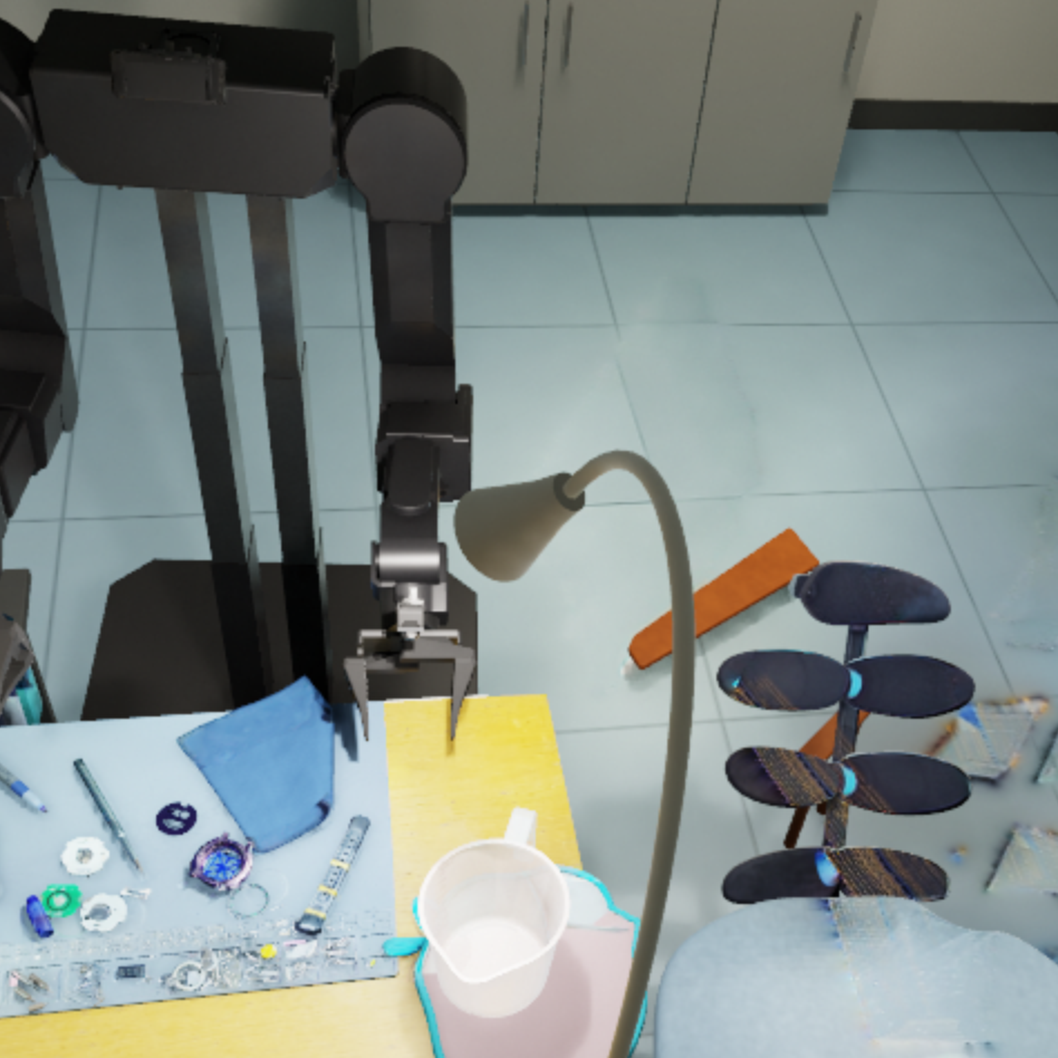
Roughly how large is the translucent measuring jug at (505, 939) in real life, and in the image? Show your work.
Physical size ≈ 15.4 cm
Endpoints: (464, 845), (533, 1002)
Apparent size = sqrt((533 - 464)^2 + (1002 - 845)^2) = 171 px
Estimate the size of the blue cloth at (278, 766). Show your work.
Physical size ≈ 12.4 cm
Endpoints: (218, 797), (334, 739)
Apparent size = sqrt((334 - 218)^2 + (797 - 739)^2) = 130 px
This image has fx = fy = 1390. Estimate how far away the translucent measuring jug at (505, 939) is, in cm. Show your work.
Distance from the camera = focal length * physical size / apparent size = 1390 * 15.4 / 171 = 125.2 cm
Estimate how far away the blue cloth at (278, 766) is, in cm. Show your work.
Distance from the camera = focal length * physical size / apparent size = 1390 * 12.4 / 130 = 132.6 cm
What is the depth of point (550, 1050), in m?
1.224
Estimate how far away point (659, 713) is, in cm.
259.6
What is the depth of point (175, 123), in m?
1.291
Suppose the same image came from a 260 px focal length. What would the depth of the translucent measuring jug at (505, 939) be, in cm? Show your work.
Distance from the camera = focal length * physical size / apparent size = 260 * 15.4 / 171 = 23.4 cm
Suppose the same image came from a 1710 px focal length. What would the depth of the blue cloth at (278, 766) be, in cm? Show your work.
Distance from the camera = focal length * physical size / apparent size = 1710 * 12.4 / 130 = 163.1 cm
